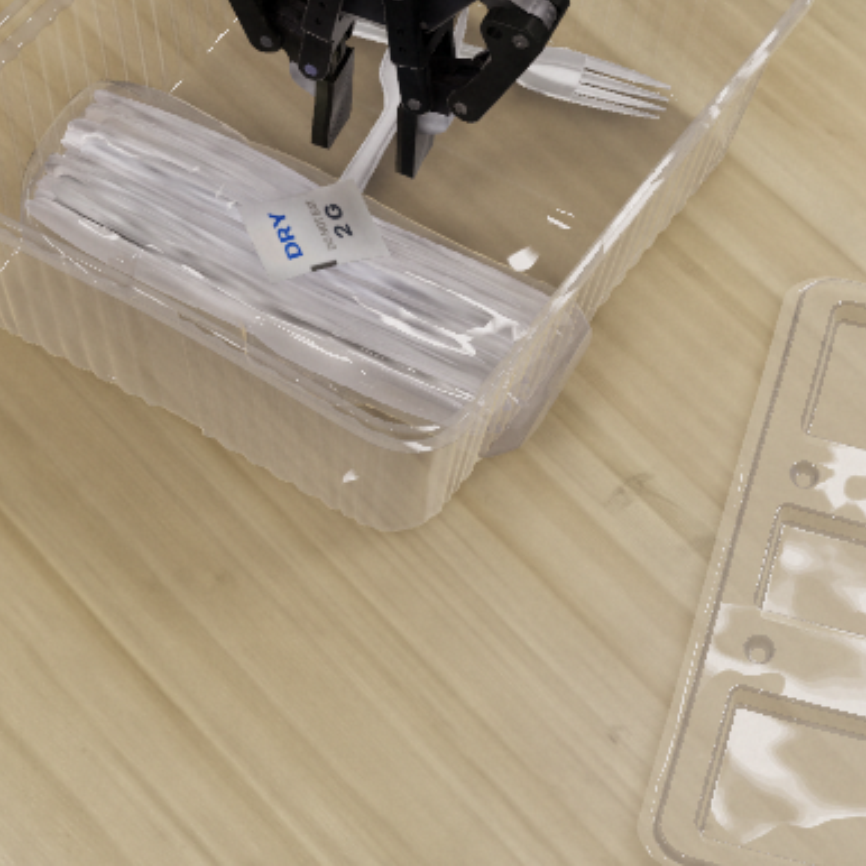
the small white sachet width (real): 0.05 m.
the small white sachet depth value: 1.28 m.
